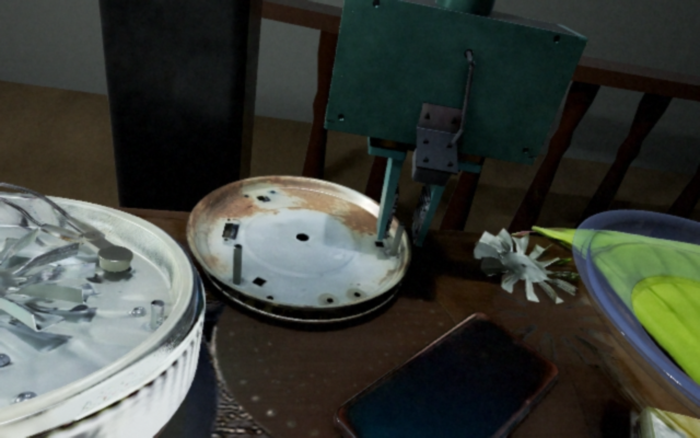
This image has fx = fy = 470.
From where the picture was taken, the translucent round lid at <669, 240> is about 458 mm away.
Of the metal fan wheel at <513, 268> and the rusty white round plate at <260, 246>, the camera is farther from the metal fan wheel.
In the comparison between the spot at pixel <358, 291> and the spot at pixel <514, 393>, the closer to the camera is the spot at pixel <514, 393>.
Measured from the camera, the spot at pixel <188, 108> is 488 mm away.
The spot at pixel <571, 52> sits 288 mm from the camera.
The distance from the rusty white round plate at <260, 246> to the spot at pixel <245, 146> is 228 mm.
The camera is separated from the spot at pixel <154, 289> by 255 mm.
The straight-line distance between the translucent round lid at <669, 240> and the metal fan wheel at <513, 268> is 165 mm.
